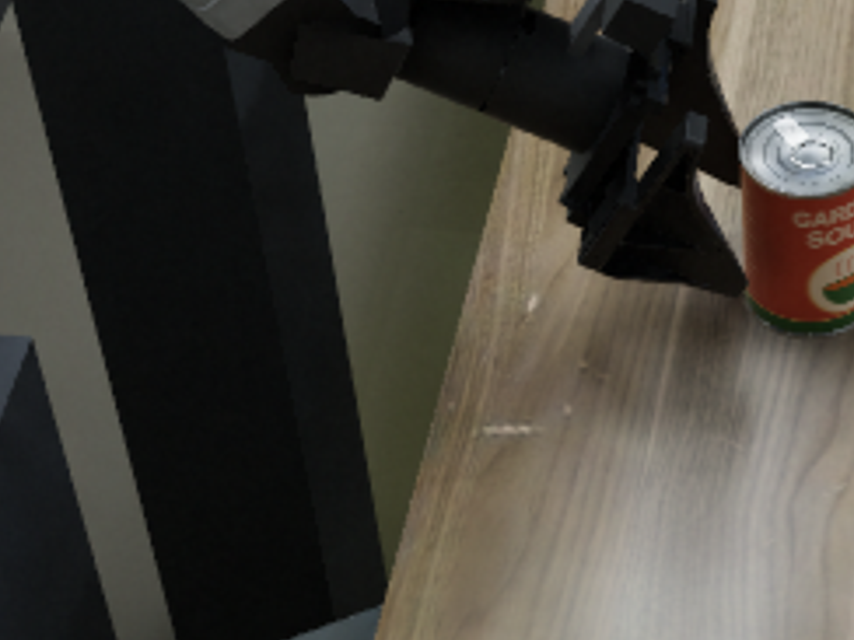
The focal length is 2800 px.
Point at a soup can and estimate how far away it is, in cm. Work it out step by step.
Pixel: (827, 159)
Edges: (808, 102), (808, 339)
Span in pixels = 339 − 102 = 237 px
Physical span ≈ 11.9 cm
Distance = focal length × physical span / span in pixels = 2800 × 11.9 / 237 = 140.6 cm
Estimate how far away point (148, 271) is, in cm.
198.1
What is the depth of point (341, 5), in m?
1.28
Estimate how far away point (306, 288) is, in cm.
206.0
